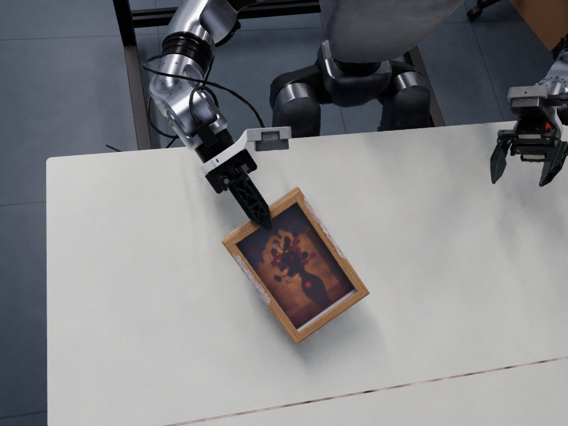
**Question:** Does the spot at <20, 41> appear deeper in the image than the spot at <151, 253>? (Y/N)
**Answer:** Y.

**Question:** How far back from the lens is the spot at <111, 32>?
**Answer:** Depth: 72.4 inches.

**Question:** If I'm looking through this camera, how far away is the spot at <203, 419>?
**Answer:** Estimated at 27.8 inches.

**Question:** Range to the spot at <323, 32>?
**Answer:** Around 77.2 inches.

